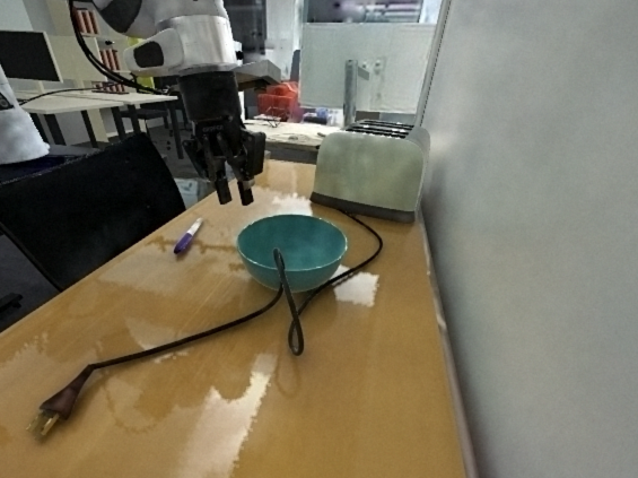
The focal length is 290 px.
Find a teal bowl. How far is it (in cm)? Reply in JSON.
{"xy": [302, 237], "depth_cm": 52.4}
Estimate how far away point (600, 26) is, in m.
0.242
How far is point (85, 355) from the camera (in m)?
0.330
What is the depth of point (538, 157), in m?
0.301
